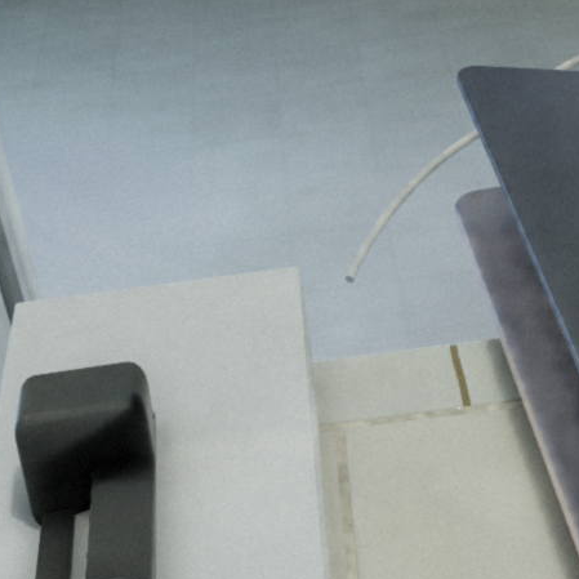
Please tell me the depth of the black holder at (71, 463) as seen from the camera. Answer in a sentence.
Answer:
The camera is separated from the black holder at (71, 463) by 490 mm.
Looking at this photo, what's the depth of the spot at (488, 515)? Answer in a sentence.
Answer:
The camera depth at the spot at (488, 515) is 527 mm.
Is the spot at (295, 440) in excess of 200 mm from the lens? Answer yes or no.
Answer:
Yes
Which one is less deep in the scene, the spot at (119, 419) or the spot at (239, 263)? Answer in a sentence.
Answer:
Between the spot at (119, 419) and the spot at (239, 263), the one more in the foreground is the spot at (119, 419).
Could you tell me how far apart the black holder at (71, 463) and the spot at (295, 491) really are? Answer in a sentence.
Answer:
The actual distance between the black holder at (71, 463) and the spot at (295, 491) is close to 73 mm.
